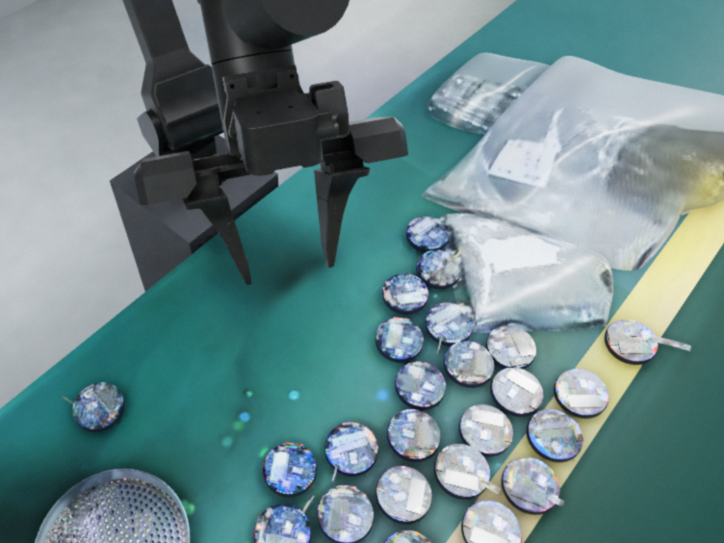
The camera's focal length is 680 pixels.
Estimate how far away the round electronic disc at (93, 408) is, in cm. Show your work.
Real span ≈ 4.6 cm
Edge pixels: (73, 417), (124, 397)
Span in the image = √((124 − 73)² + (417 − 397)²) = 55 px
Distance = focal length × real span / span in the image = 680 × 4.6 / 55 = 56.9 cm
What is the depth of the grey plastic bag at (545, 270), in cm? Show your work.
Real span ≈ 14.4 cm
Edge pixels: (461, 273), (611, 269)
Span in the image = √((611 − 461)² + (273 − 269)²) = 150 px
Distance = focal length × real span / span in the image = 680 × 14.4 / 150 = 65.3 cm
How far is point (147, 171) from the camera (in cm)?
44.3
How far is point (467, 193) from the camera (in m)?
0.751
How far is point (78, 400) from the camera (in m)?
0.611
